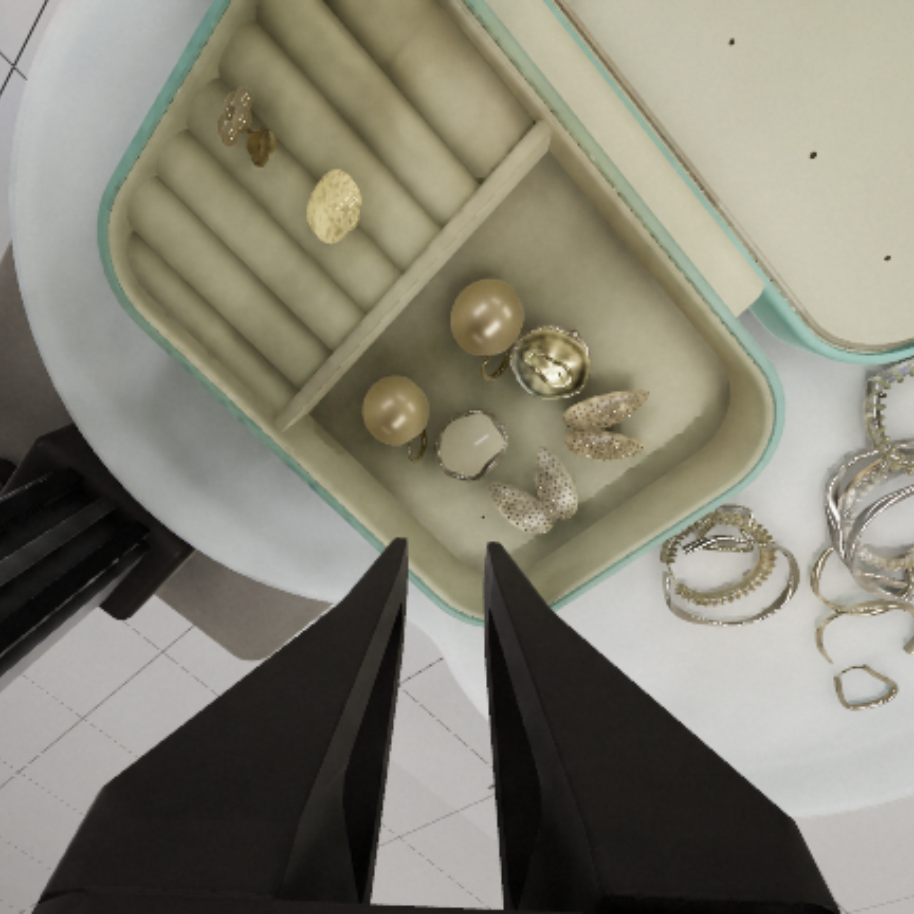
### Are my finger tips less than 2.4 cm off from the surface at 309,390? Answer in JSON.
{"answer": false}

### My fingers vs the butterfly earring seen at 555,498: how far apart, left to right, in centimeters? Answer in JSON. Positive means right.
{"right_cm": 3.2}

### How would the gripper need to translate, in its own coordinates, for its tips to touch the silver hoop seen at 834,481, in centimeters? Answer in JSON. Count right and down and forward as positive.
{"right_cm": 11.2, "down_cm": -0.1, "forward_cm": 3.5}

